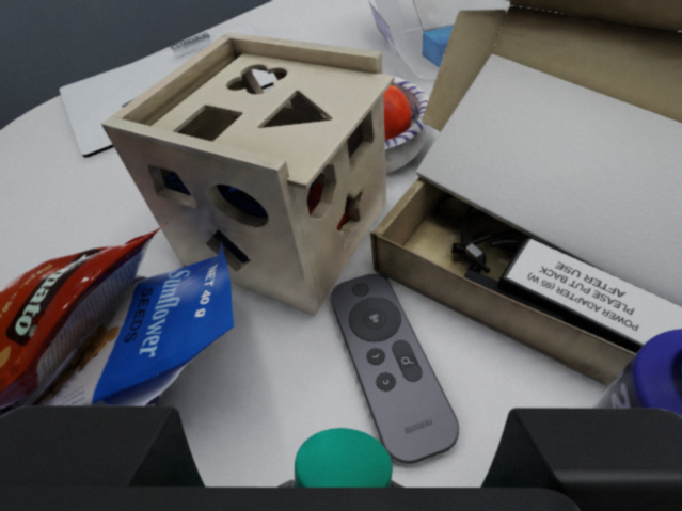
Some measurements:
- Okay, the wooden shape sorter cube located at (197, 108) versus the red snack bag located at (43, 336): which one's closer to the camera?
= red snack bag
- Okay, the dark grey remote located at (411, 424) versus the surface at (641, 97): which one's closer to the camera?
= dark grey remote located at (411, 424)
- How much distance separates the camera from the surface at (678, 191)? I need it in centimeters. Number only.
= 29.5
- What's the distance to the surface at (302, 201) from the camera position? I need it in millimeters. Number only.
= 274
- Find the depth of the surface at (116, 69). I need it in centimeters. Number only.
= 65.9
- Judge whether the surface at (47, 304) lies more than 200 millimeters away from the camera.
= yes
